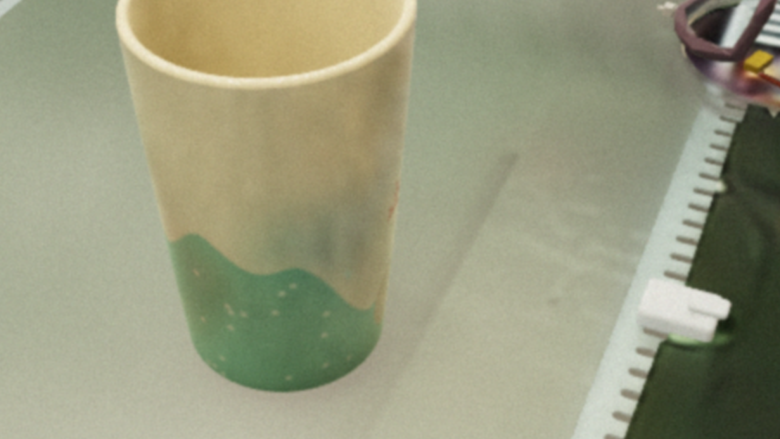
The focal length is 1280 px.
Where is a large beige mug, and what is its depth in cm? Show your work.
Location: (277, 260)
Edge pixels: (147, 160), (402, 160)
Apparent size = 402 - 147 = 255 px
Physical size ≈ 8.0 cm
Distance from the camera = focal length · physical size / apparent size = 1280 · 8.0 / 255 = 40.2 cm
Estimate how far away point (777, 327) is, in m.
0.460
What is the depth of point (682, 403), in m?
0.434
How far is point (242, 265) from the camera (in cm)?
40.4
